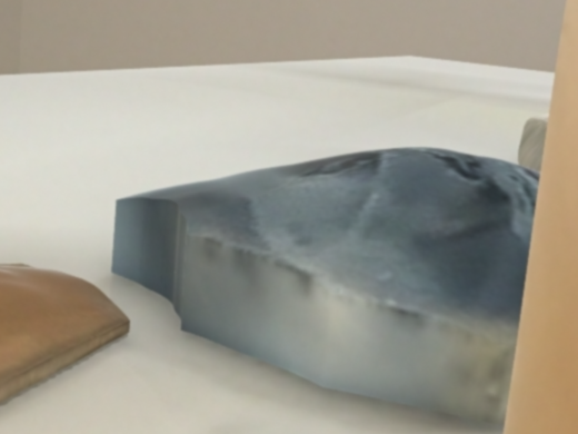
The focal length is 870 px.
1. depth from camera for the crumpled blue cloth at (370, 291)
160 mm.
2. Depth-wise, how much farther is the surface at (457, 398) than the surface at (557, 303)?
60 mm.
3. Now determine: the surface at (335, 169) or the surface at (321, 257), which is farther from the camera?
The surface at (335, 169).
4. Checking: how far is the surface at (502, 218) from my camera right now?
178 mm.
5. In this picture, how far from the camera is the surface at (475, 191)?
182 mm.
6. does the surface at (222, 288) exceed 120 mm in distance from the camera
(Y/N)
Y.
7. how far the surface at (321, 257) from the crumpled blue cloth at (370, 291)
12 mm.
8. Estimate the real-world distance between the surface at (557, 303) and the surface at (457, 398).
64 mm.
